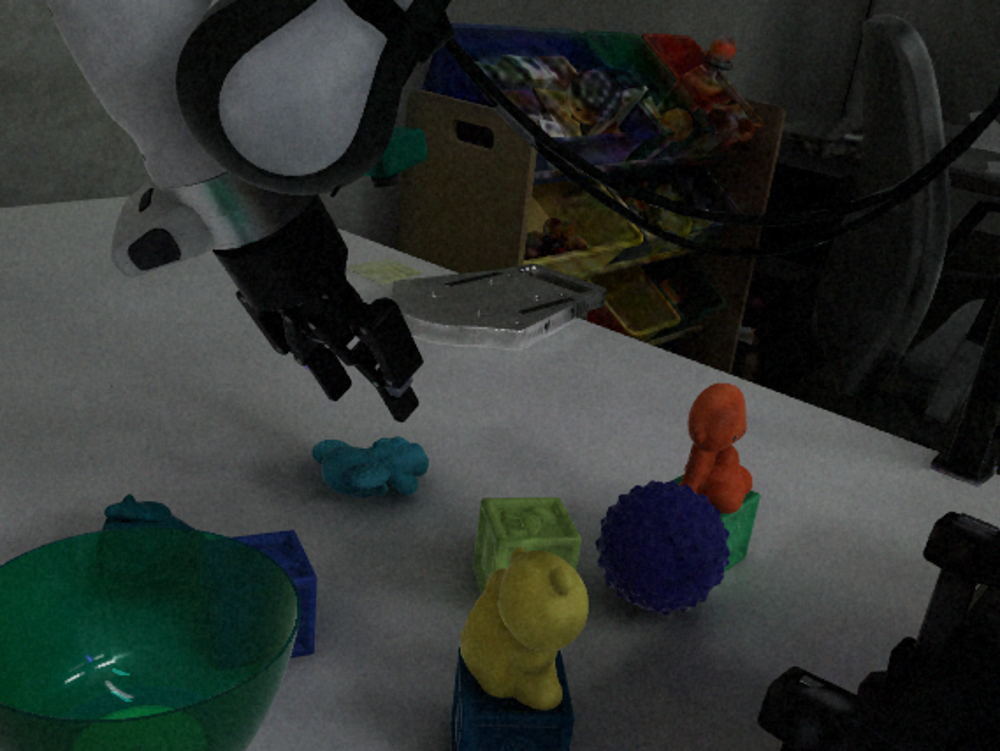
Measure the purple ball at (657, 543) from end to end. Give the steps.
Real size ≈ 8.3 cm
Edge pixels: (605, 517), (723, 576)
Apparent size = √((723 - 605)² + (576 - 517)²) = 132 px
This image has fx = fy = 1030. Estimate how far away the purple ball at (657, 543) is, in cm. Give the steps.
Distance from the camera = focal length × real size / apparent size = 1030 × 8.3 / 132 = 64.8 cm
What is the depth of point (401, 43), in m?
0.459
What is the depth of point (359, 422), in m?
0.881
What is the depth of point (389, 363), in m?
0.665
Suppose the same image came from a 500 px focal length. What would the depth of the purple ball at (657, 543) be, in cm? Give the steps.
Distance from the camera = focal length × real size / apparent size = 500 × 8.3 / 132 = 31.4 cm
